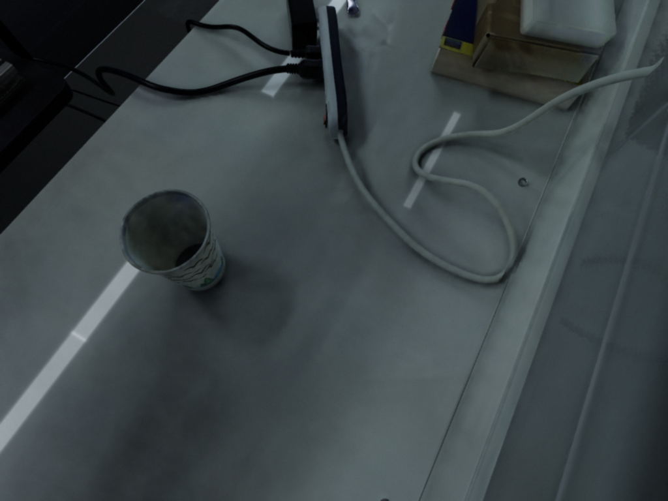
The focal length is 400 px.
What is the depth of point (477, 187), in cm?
47.4
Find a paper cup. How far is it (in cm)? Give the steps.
Location: (182, 235)
Endpoints: (152, 193), (184, 286)
Size in pixels = √((184 − 152)² + (286 − 193)²) = 98 px
Real size ≈ 10.5 cm
Distance from the camera = focal length × real size / size in pixels = 400 × 10.5 / 98 = 42.9 cm
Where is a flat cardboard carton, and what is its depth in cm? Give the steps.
Location: (563, 58)
Endpoints: (474, 30), (601, 49)
Size in pixels = √((601 − 474)² + (49 − 30)²) = 128 px
Real size ≈ 15.9 cm
Distance from the camera = focal length × real size / size in pixels = 400 × 15.9 / 128 = 49.7 cm
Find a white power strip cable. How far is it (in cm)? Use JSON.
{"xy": [622, 74], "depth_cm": 35.3}
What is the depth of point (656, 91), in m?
0.382
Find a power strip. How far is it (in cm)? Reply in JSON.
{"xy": [333, 50], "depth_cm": 56.2}
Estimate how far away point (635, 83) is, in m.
0.453
